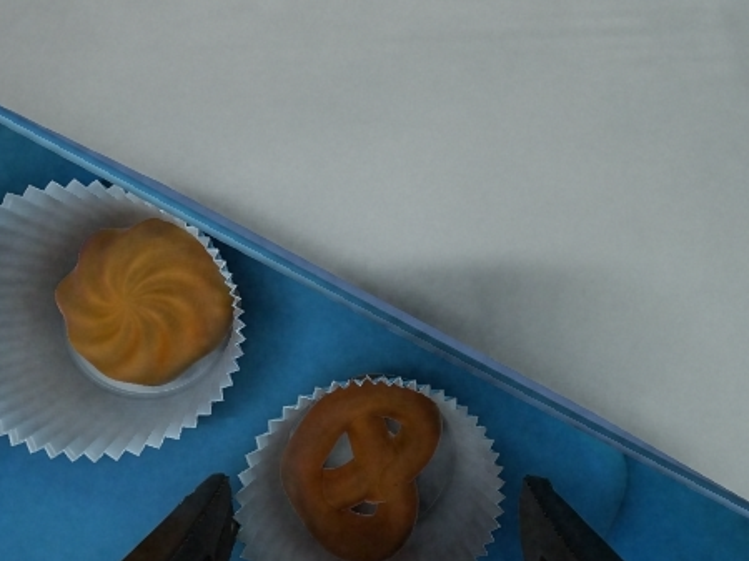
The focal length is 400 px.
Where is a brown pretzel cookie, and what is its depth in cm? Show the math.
Position in the image: (342, 488)
Edge pixels: (286, 445), (416, 483)
Apparent size = √((416 − 286)² + (483 − 445)²) = 135 px
True size ≈ 3.5 cm
Distance from the camera = focal length × true size / apparent size = 400 × 3.5 / 135 = 10.4 cm
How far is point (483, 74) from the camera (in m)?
0.125
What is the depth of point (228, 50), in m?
0.120
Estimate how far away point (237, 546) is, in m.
0.112
